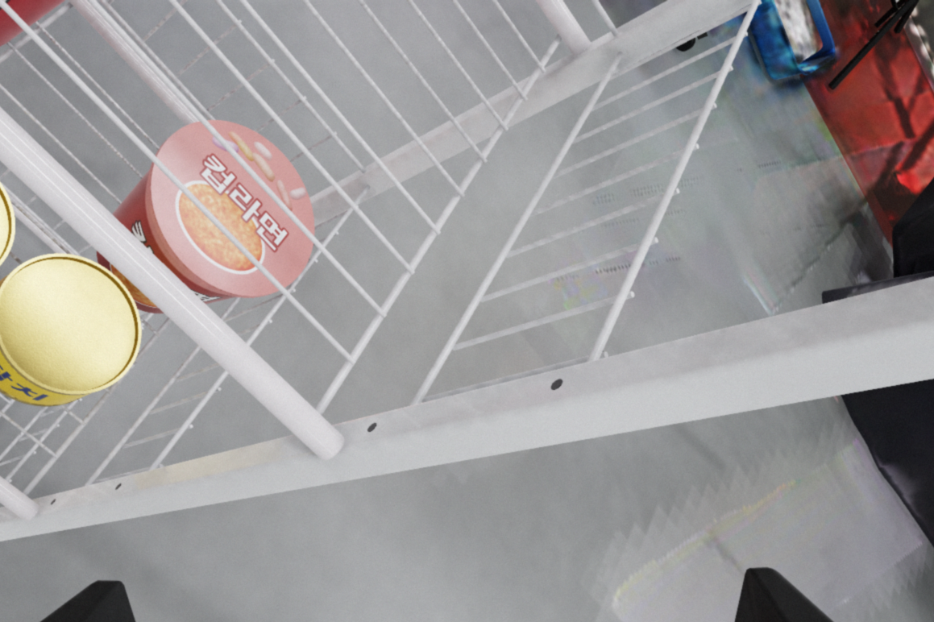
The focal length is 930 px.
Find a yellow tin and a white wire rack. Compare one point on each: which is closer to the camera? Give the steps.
Yellow tin: pixel (31, 316), depth ≈ 46.9 cm
White wire rack: pixel (743, 355), depth ≈ 20.1 cm
Comparison: 20.1 < 46.9
Answer: white wire rack
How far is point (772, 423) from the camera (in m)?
1.723
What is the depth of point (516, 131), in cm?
134.0
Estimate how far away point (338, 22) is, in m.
1.134
